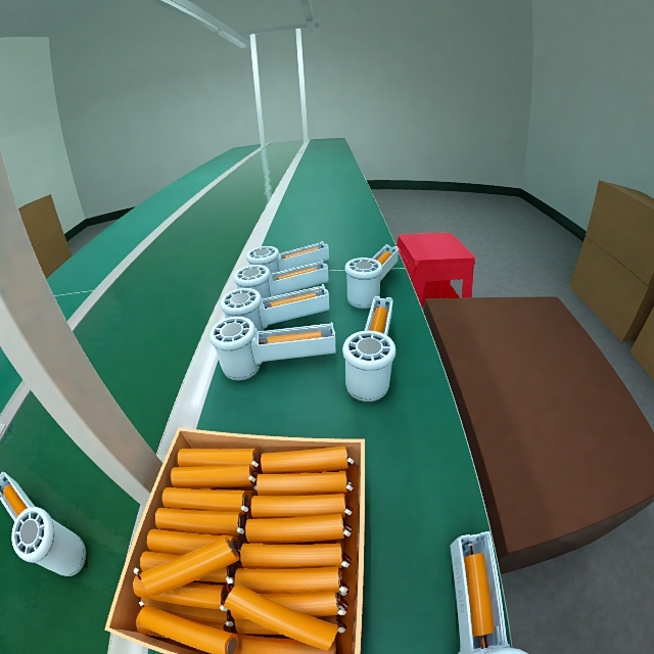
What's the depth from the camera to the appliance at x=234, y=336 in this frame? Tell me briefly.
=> Somewhere near 36.8 cm.
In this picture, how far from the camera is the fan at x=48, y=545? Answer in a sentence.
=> I'd say 16.4 cm.
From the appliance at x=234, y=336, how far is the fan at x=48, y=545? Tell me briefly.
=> About 29.9 cm, straight-line.
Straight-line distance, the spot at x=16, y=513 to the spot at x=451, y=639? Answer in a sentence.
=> The distance is about 42.4 cm.
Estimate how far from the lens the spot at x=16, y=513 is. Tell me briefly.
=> Looks like 19.4 cm.
